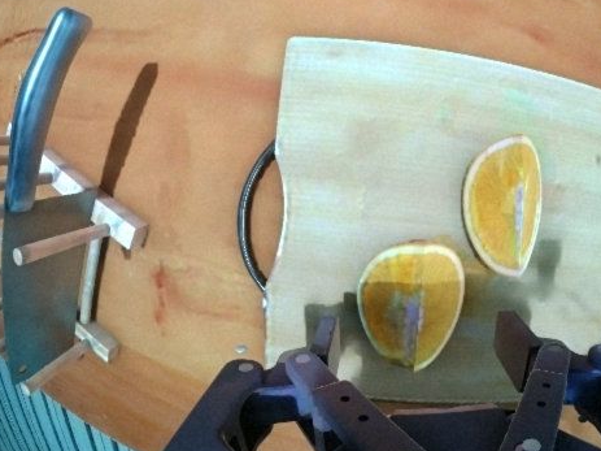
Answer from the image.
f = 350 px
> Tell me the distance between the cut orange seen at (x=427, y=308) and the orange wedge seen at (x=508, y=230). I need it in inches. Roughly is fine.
2 in
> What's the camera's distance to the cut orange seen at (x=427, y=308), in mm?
167 mm
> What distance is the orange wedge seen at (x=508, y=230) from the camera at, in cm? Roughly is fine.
16 cm
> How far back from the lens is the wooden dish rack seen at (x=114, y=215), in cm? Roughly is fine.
24 cm
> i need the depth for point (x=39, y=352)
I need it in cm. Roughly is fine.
24 cm
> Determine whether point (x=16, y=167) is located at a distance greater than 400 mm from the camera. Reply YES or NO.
NO
